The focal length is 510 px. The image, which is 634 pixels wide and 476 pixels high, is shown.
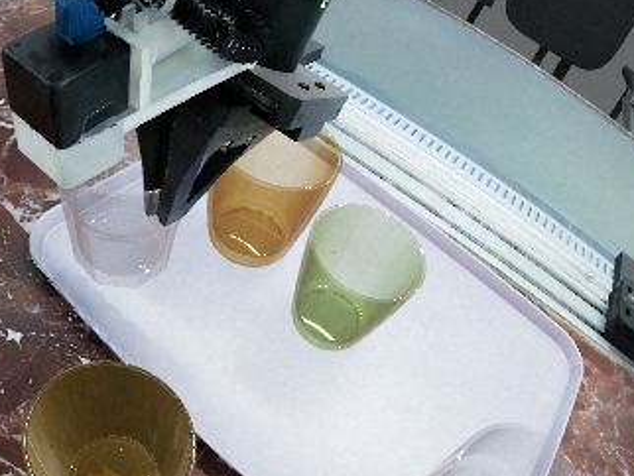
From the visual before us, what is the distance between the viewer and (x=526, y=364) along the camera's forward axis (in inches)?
15.01

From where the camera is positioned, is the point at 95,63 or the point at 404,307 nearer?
the point at 95,63

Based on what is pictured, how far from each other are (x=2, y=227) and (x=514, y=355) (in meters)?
0.40

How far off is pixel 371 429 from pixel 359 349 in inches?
2.32

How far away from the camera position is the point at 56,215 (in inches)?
12.83

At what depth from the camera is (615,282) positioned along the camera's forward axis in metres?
0.49

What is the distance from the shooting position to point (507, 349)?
0.39m

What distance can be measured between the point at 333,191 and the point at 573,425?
0.932 feet

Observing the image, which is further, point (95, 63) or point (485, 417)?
point (485, 417)

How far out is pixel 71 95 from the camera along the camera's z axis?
0.13 m

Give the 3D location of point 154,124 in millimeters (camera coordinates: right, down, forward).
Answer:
(-72, -50, 215)

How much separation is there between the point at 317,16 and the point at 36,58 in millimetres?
121

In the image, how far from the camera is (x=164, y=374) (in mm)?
289

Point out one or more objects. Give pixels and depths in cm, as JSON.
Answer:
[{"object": "light green short glass", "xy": [379, 262], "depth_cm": 34.0}, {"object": "dark amber glass", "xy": [79, 461], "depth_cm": 23.6}]

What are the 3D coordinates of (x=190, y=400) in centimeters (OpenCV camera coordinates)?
(-7.4, 9.5, 28.4)

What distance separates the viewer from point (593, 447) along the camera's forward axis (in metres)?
0.35

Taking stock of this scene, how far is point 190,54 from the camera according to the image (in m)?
0.18

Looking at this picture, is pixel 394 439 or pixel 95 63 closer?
pixel 95 63
